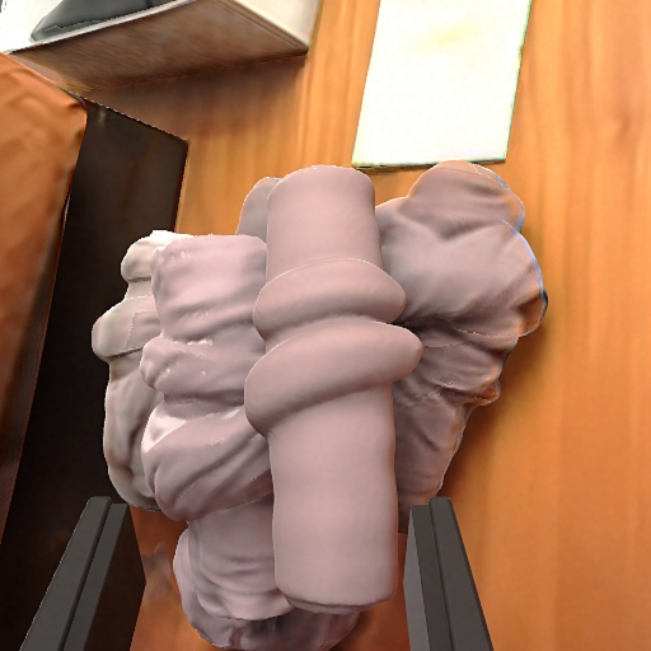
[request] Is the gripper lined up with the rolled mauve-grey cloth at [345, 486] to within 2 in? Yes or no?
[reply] yes
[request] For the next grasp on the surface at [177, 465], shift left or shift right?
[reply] left
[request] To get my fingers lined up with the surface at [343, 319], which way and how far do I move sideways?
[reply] right: 0.6 in
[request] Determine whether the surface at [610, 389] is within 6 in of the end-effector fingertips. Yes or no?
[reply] yes
